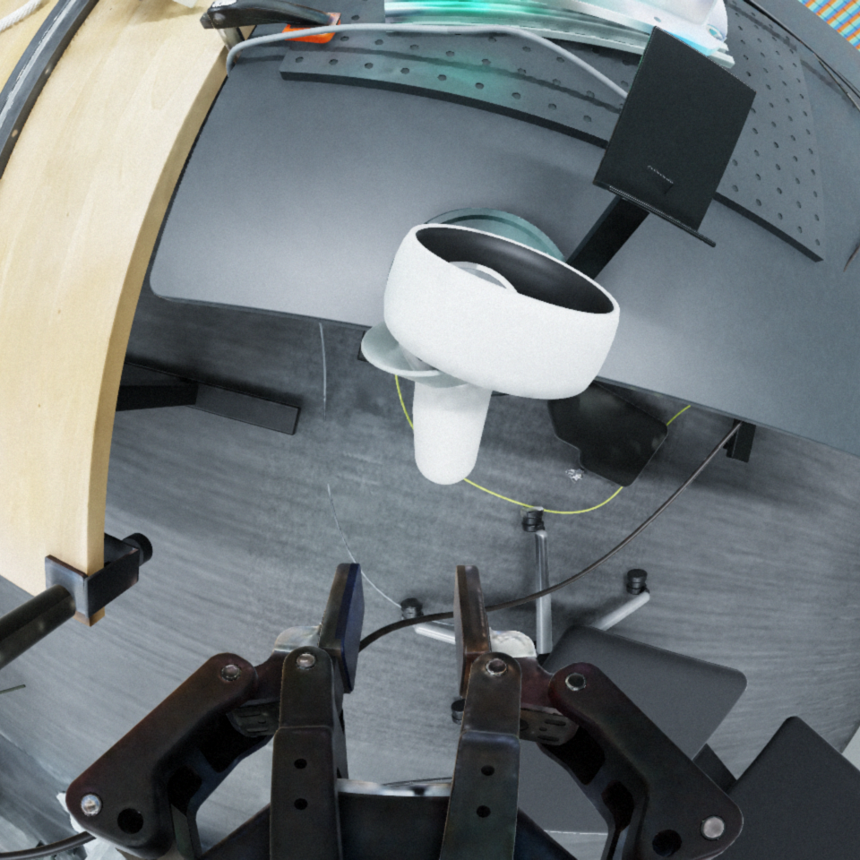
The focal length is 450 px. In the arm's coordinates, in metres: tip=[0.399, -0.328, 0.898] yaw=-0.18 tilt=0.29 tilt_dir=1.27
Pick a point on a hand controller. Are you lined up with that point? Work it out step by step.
Hand controller: at (455, 282)
Spot straight below the gripper: (411, 418)
Offset right in the picture: about 0.014 m
Offset up in the picture: about 0.092 m
Picture right, in the arm's axes = (cos(yaw), sin(yaw)) = (cos(-0.18), sin(-0.18)) = (0.984, -0.179)
Picture up, in the arm's axes = (-sin(yaw), cos(yaw)) = (0.179, 0.984)
Move = offset right * picture right + offset up * picture up = 0.014 * (0.984, -0.179) + 0.092 * (0.179, 0.984) = (0.030, 0.088) m
New position = tip + move = (0.399, -0.328) + (0.030, 0.088) = (0.429, -0.240) m
Distance to move = sqrt(0.030^2 + 0.088^2) = 0.093 m
Lined up (within 0.02 m)? 0.093 >= 0.02, so no
